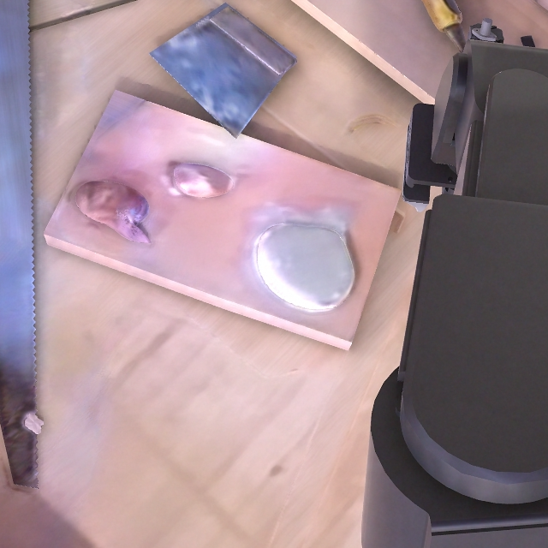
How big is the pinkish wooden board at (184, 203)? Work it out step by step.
True size ~ 27.0 cm
Edge pixels: (77, 166), (375, 271)
Size in the image = sqrt((375 - 77)**2 + (271 - 166)**2) = 316 px
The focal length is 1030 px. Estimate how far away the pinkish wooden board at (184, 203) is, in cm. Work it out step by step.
Depth = focal length * true size / size in the image = 1030 * 27.0 / 316 = 88.0 cm
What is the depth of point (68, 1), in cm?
96.8
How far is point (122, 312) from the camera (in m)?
0.867
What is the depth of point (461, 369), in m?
0.428
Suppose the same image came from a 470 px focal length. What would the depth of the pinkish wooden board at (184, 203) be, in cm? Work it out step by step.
Depth = focal length * true size / size in the image = 470 * 27.0 / 316 = 40.2 cm
